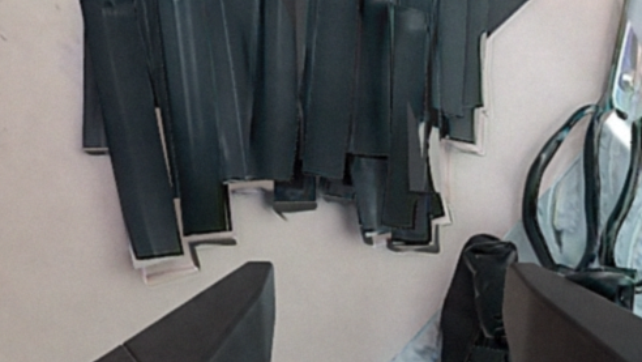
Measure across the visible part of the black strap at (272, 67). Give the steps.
Physical size ~ 2.0 cm
Edges: (255, 66), (297, 69)
Size in pixels = sqrt((297 - 255)**2 + (69 - 66)**2) = 42 px
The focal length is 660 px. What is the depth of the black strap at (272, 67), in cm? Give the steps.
Distance from the camera = focal length * physical size / size in pixels = 660 * 2.0 / 42 = 31.4 cm
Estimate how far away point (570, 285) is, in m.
0.093
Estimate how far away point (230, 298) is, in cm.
8.7
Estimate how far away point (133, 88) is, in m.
0.300
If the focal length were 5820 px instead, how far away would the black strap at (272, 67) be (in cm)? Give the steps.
Distance from the camera = focal length * physical size / size in pixels = 5820 * 2.0 / 42 = 277.1 cm
